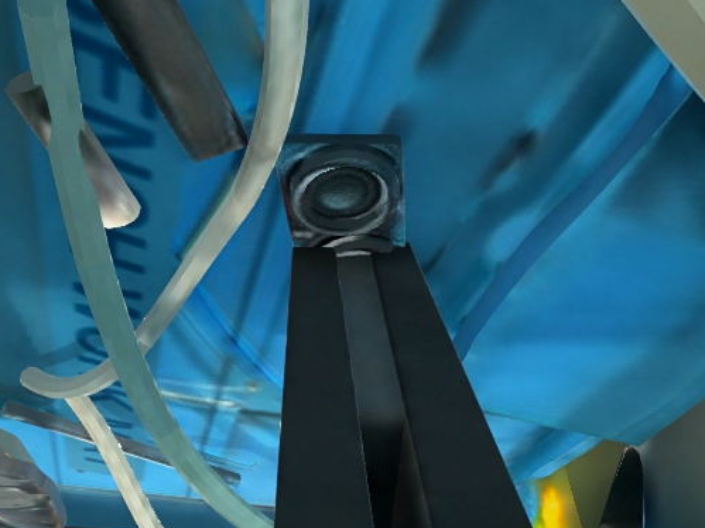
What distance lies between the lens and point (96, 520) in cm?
19.8

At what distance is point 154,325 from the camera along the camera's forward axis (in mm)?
104

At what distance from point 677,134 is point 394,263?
1.52 inches

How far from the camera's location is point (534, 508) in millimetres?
165

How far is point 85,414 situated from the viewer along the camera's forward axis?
12.7 centimetres

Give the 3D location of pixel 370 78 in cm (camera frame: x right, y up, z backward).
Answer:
(0.2, 2.2, -7.7)

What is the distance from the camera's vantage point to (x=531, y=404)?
0.118 m

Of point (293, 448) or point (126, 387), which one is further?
point (126, 387)

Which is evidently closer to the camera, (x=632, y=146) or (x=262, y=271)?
(x=632, y=146)

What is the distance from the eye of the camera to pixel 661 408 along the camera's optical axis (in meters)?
0.121

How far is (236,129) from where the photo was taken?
0.259 ft

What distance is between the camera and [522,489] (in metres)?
0.170

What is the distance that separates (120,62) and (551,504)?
5.66 inches

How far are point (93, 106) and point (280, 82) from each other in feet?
0.089

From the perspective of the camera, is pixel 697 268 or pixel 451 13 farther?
pixel 697 268

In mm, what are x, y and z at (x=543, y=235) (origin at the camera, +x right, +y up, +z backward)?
(27, 4, -95)

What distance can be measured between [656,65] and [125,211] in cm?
6.9
